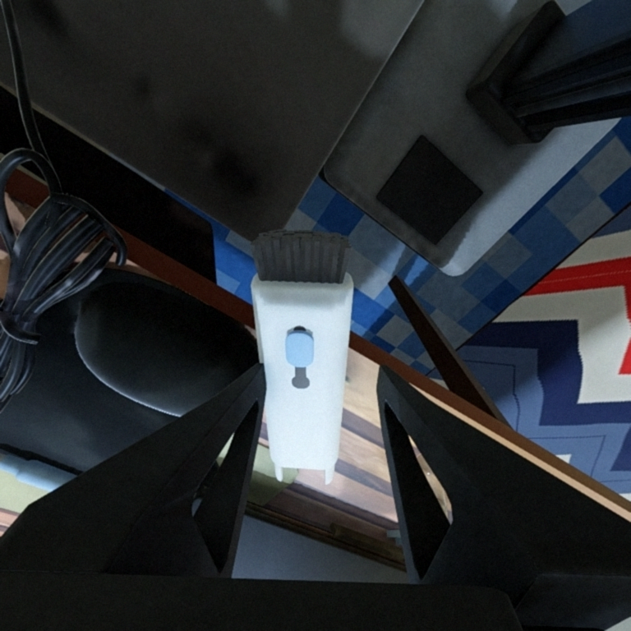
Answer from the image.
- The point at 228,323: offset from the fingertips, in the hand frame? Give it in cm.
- 4.3cm to the left, 1.4cm up and 1.8cm forward.
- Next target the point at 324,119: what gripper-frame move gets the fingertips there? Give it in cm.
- 0.1cm to the right, 11.5cm up and 21.4cm forward.
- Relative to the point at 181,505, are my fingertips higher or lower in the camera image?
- Higher.
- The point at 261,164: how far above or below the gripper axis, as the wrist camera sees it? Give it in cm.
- 7.9cm up.
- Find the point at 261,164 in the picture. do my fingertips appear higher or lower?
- Lower.
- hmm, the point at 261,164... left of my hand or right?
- Left.
